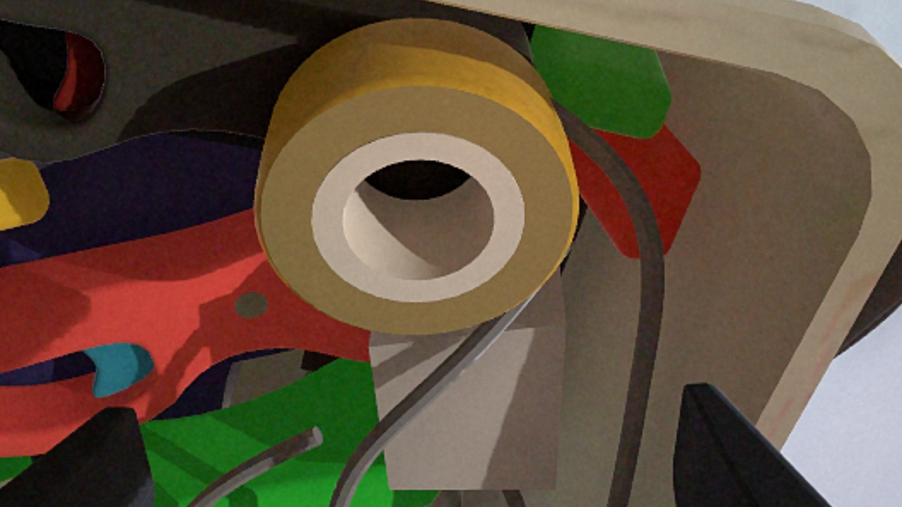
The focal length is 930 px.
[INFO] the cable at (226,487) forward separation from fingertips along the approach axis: 4cm.
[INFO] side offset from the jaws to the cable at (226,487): Left by 4cm.
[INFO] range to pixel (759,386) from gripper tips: 5cm.
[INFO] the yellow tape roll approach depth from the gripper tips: 3cm.
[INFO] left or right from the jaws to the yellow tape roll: Right.
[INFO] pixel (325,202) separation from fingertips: 3cm.
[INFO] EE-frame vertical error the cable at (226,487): Down by 5cm.
